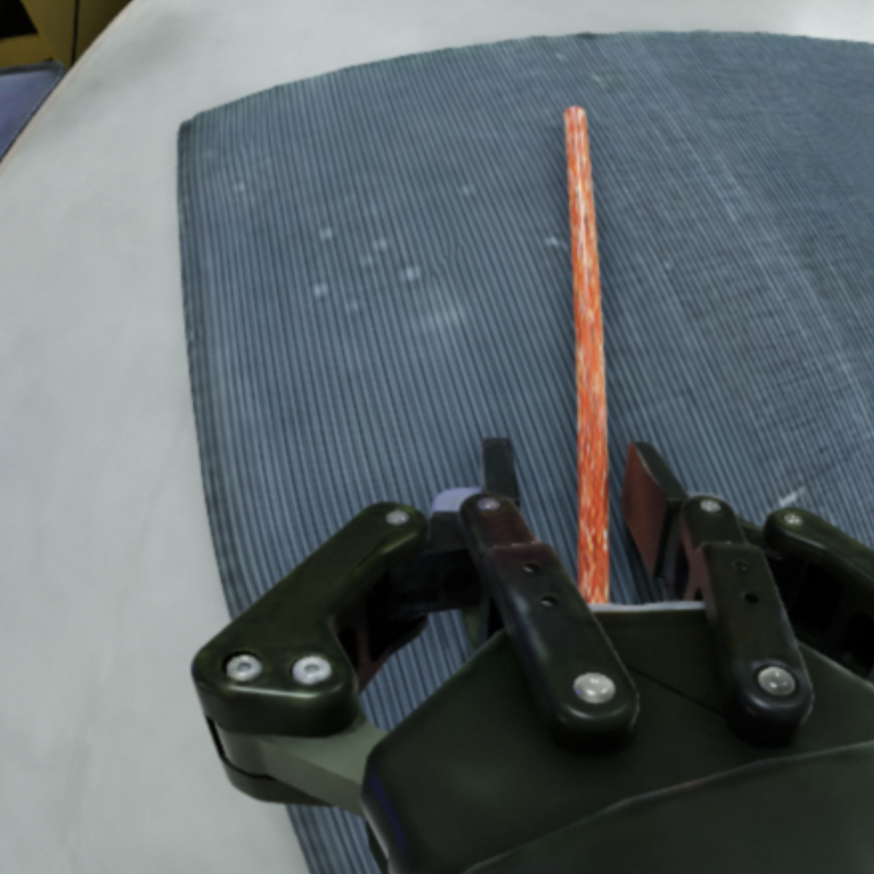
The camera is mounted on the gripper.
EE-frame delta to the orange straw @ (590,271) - right: 1.1 cm; up: 4.8 cm; forward: 4.3 cm
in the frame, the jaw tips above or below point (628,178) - below
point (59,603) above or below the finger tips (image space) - below
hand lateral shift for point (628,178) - right: 3.3 cm
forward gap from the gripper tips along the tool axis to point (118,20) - 18.3 cm
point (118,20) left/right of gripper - left
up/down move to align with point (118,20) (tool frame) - up: 19.6 cm
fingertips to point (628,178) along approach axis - 8.5 cm
